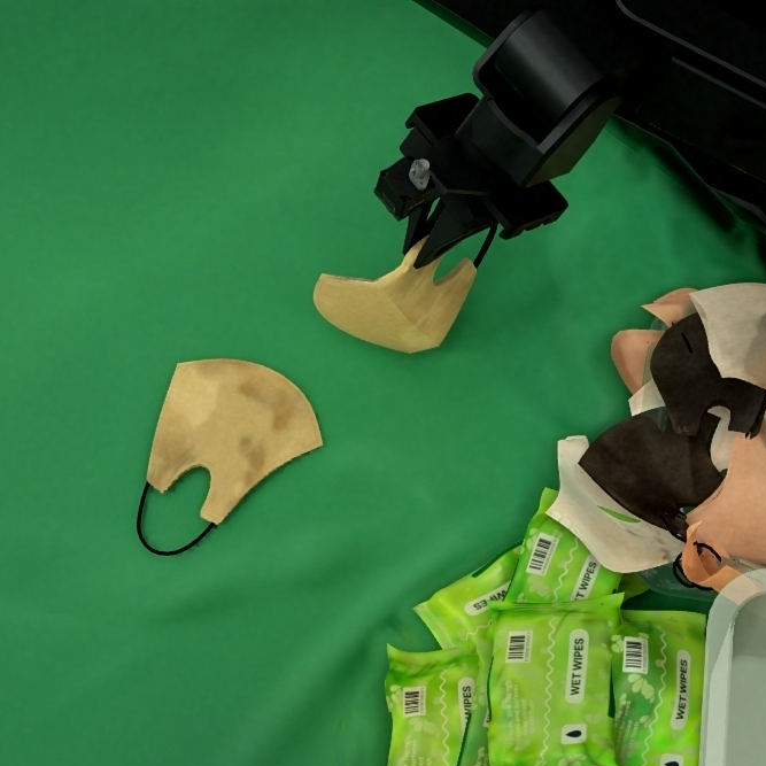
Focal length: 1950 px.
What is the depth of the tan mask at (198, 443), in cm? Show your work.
True size ≈ 12.5 cm
Endpoints: (144, 486), (284, 377)
Size in the image = √((284 − 144)² + (486 − 377)²) = 177 px
Distance = focal length × true size / size in the image = 1950 × 12.5 / 177 = 137.7 cm
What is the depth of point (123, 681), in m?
1.326
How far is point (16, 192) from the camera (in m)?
1.420
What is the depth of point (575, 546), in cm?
133.7
